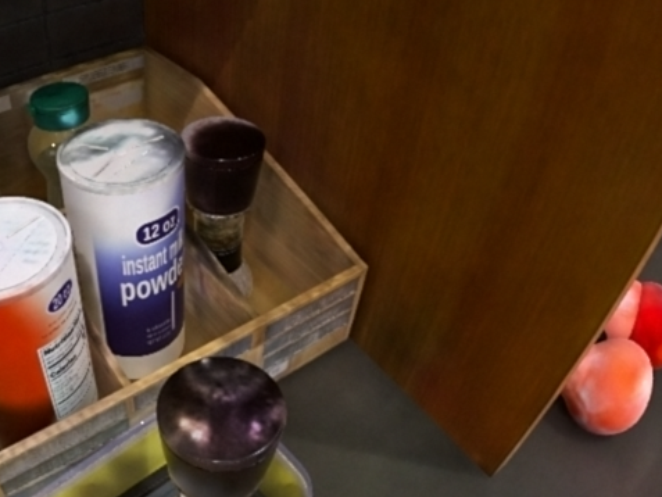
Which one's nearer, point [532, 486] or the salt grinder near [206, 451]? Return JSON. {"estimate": "salt grinder near [206, 451]"}
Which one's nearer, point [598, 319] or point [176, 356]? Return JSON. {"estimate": "point [598, 319]"}
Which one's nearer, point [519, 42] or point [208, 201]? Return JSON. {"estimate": "point [519, 42]"}
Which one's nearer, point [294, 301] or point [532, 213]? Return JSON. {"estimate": "point [532, 213]"}
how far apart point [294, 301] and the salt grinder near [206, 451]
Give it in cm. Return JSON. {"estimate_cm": 17.9}
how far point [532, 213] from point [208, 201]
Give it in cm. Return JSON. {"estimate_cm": 21.6}
